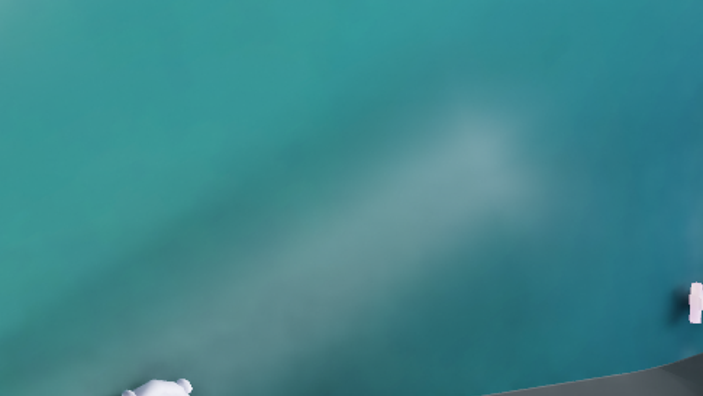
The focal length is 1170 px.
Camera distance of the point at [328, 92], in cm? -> 12.2 cm.
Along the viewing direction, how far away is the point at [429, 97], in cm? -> 13.0 cm.
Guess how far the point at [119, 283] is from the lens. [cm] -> 11.2 cm.
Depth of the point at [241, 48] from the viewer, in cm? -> 11.4 cm.
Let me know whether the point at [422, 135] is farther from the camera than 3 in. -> Yes.
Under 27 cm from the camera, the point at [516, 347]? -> Yes.
